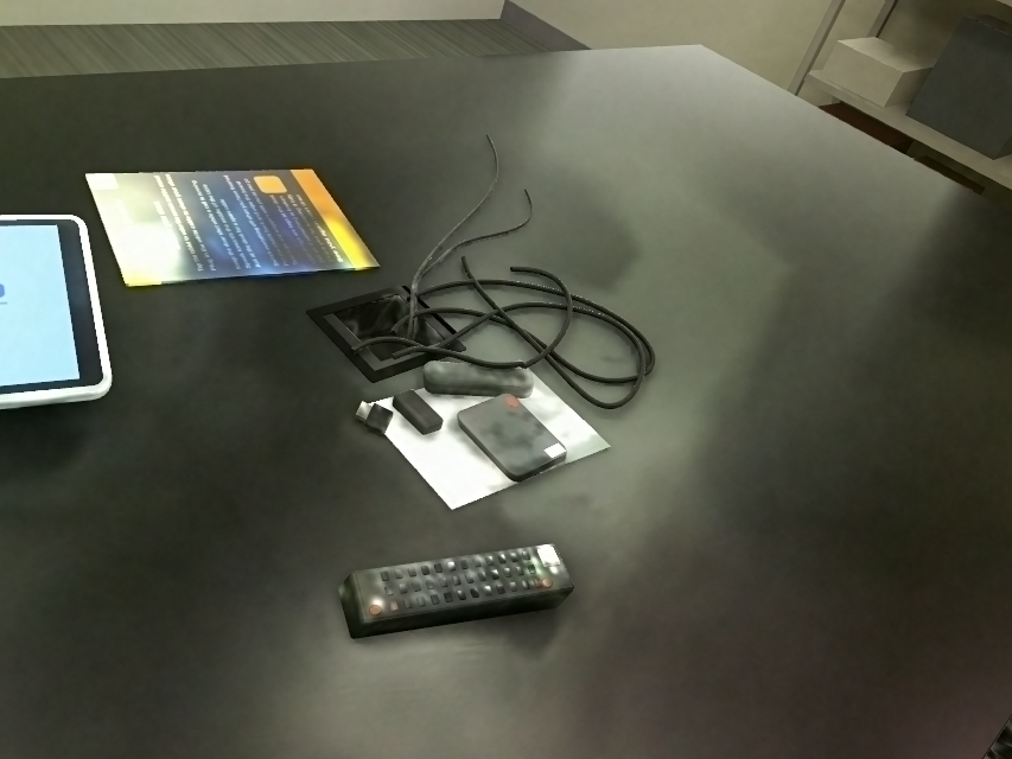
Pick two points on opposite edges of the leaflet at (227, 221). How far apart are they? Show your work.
Physical span ≈ 26.5 cm
Edge pixels: (105, 230), (342, 214)
Apparent span = √((342 − 105)² + (230 − 214)²) = 238 px
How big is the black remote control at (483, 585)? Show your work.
Physical span ≈ 17.3 cm
Edge pixels: (341, 607), (568, 572)
Apparent span = √((568 − 341)² + (607 − 572)²) = 230 px
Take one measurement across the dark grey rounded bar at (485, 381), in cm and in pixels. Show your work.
Physical span ≈ 11.2 cm
Edge pixels: (422, 376), (533, 385)
Apparent span = √((533 − 422)² + (385 − 376)²) = 111 px
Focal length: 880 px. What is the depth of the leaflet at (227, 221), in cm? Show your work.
Distance = focal length × physical span / apparent span = 880 × 26.5 / 238 = 98.0 cm
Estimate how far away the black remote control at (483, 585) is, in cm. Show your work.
Distance = focal length × physical span / apparent span = 880 × 17.3 / 230 = 66.2 cm
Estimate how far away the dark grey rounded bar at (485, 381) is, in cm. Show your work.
Distance = focal length × physical span / apparent span = 880 × 11.2 / 111 = 88.8 cm
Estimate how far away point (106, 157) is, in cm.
100.5
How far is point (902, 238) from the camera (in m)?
1.43
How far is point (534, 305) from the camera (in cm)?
97.8
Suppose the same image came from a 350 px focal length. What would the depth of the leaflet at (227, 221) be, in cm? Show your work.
Distance = focal length × physical span / apparent span = 350 × 26.5 / 238 = 39.0 cm
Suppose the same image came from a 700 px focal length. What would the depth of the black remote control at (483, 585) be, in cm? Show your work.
Distance = focal length × physical span / apparent span = 700 × 17.3 / 230 = 52.7 cm
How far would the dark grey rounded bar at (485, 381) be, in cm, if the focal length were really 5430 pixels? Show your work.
Distance = focal length × physical span / apparent span = 5430 × 11.2 / 111 = 547.9 cm
